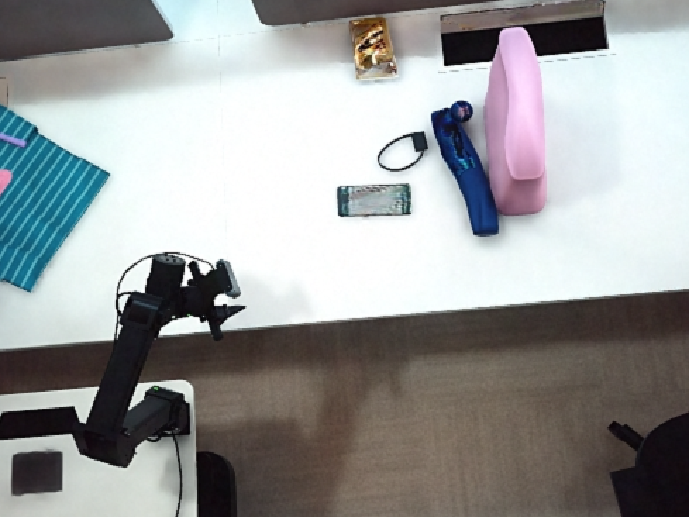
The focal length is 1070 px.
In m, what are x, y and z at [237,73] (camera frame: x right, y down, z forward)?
(-0.249, -0.429, 2.495)

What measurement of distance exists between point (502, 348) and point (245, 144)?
1.02 metres

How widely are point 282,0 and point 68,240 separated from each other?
0.72m

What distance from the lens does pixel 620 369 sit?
296.5 centimetres

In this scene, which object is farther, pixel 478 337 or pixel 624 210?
pixel 478 337

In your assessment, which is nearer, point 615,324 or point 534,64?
point 534,64

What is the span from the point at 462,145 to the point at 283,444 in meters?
1.11

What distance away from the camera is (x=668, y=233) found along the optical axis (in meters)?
2.29

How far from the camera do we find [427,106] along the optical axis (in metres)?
2.42

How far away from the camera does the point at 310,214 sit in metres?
2.39

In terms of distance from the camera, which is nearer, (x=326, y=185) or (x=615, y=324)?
(x=326, y=185)

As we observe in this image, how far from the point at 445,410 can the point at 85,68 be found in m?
1.33

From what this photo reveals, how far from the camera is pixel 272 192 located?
2.41 m

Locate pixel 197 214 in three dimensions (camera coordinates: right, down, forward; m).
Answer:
(-0.329, -0.098, 2.415)

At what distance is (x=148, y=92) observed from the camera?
8.227 feet

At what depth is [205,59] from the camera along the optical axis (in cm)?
251.4

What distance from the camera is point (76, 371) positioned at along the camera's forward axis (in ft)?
10.28

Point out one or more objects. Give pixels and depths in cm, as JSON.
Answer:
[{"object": "phone", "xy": [402, 197], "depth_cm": 236.4}, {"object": "blue bent cylinder", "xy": [474, 186], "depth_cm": 230.5}, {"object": "pink upright slab", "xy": [513, 72], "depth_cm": 213.2}]
